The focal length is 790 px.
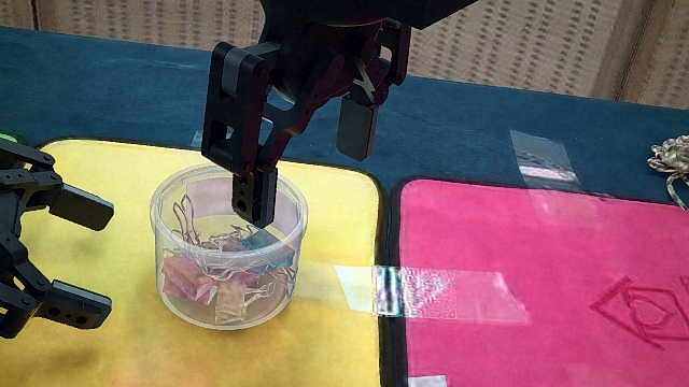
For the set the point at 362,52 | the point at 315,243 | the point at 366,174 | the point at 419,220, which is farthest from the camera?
the point at 366,174

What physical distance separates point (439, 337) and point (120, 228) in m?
0.241

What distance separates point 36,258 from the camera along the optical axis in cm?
53.2

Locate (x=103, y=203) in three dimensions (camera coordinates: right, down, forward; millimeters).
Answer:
(-162, 7, 529)

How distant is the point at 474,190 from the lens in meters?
0.666

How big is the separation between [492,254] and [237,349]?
0.217 metres

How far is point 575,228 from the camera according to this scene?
0.642 m

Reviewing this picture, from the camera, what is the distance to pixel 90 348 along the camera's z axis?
18.74 inches

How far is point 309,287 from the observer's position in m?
0.544

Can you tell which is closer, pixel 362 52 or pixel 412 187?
pixel 362 52

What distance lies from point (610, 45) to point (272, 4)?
91.7 centimetres

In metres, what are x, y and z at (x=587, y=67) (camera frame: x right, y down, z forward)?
(0.368, -0.192, 1.190)

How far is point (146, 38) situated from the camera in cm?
138.2

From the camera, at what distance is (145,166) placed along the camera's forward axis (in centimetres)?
63.4

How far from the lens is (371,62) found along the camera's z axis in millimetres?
417

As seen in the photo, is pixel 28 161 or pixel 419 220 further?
pixel 419 220
